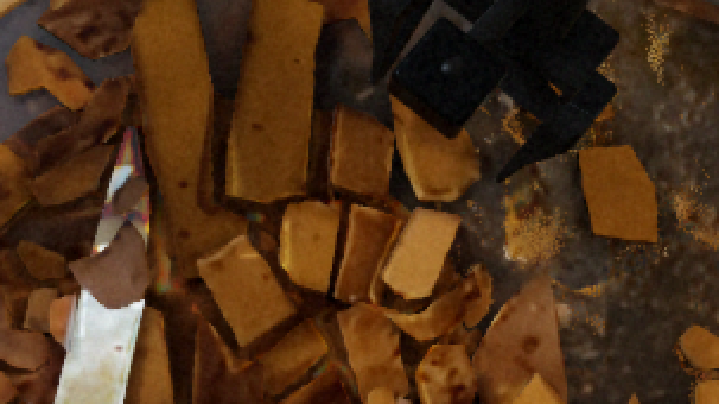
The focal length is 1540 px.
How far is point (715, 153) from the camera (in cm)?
91.0
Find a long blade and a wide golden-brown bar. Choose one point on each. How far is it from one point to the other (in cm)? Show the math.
Long blade: at (79, 393), depth ≈ 79.8 cm
Wide golden-brown bar: at (271, 129), depth ≈ 87.3 cm
Difference in the image plane ≈ 16.1 cm
Depth difference = 87.3 - 79.8 = 7.5 cm
Straight-line distance = √(difference in the image plane² + depth difference²) = √(16.1² + 7.5²) = 17.8 cm
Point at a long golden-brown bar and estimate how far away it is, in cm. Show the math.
Pixel: (169, 24)
Opposite edges: (145, 139), (213, 123)
Size in pixels = √((213 - 145)² + (139 - 123)²) = 70 px
True size ≈ 3.9 cm
Distance from the camera = focal length · true size / size in pixels = 1540 · 3.9 / 70 = 85.8 cm
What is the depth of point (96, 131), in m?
0.879
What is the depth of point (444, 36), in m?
0.731
